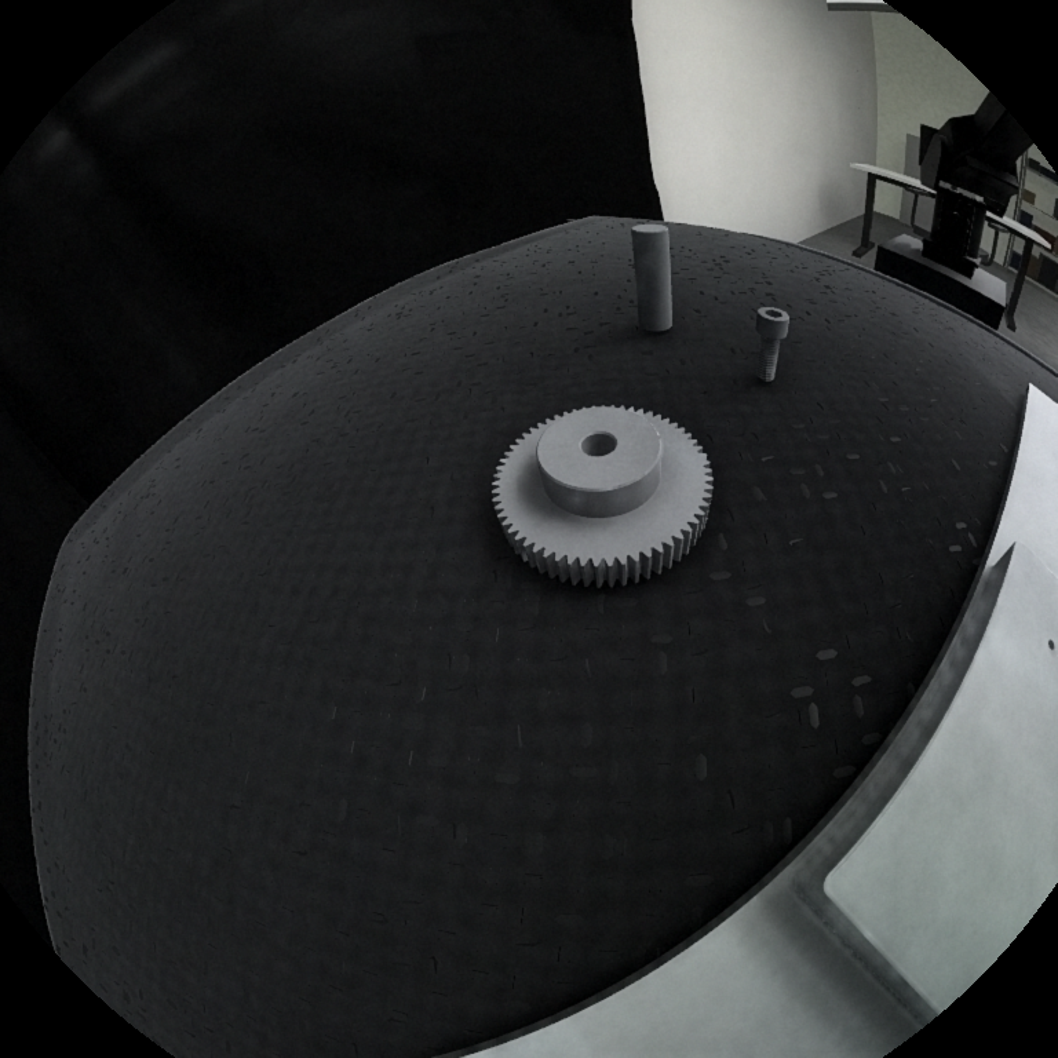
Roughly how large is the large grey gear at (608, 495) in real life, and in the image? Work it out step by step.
Actual size ~ 6.0 cm
Opposite edges: (496, 512), (713, 480)
Apparent size = sqrt((713 - 496)**2 + (512 - 480)**2) = 219 px
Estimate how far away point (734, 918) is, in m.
0.051
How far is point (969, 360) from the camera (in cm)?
14.2
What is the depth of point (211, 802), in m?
0.087
